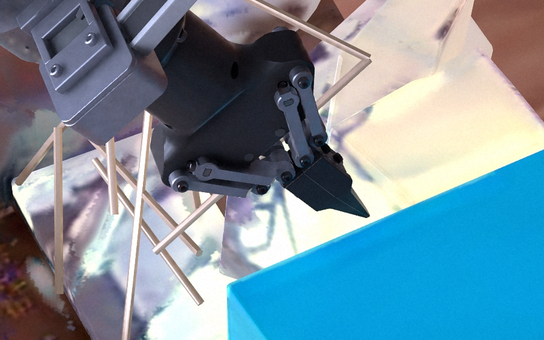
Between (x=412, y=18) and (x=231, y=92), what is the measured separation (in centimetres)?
18.2

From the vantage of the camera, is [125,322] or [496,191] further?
[125,322]

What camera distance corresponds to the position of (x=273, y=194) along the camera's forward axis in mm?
1116

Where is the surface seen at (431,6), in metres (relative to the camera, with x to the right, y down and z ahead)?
(0.085, -0.087, 1.095)

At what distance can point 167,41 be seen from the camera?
2.942ft

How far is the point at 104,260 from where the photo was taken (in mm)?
1185

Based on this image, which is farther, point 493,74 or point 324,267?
point 493,74

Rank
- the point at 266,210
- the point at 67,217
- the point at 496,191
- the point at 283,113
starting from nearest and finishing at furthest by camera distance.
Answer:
the point at 283,113 < the point at 496,191 < the point at 266,210 < the point at 67,217

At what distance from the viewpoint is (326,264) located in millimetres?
1008

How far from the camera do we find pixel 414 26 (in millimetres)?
1085

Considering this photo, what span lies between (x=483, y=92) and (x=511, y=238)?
104mm

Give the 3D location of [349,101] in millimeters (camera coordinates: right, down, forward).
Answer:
(41, -37, 1094)

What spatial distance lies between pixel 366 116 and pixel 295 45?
0.430ft

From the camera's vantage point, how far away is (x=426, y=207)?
103.2 centimetres

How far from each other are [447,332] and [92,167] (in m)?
0.322

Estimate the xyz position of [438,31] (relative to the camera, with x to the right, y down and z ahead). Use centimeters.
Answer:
(8.8, -7.3, 108.3)

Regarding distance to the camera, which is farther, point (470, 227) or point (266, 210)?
point (266, 210)

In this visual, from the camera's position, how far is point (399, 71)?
1.088 metres

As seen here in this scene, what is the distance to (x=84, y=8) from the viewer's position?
0.846 metres

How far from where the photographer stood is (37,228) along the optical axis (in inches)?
47.28

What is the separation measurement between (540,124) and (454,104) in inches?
1.82

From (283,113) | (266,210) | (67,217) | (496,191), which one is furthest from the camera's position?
(67,217)

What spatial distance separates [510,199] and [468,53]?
0.109m
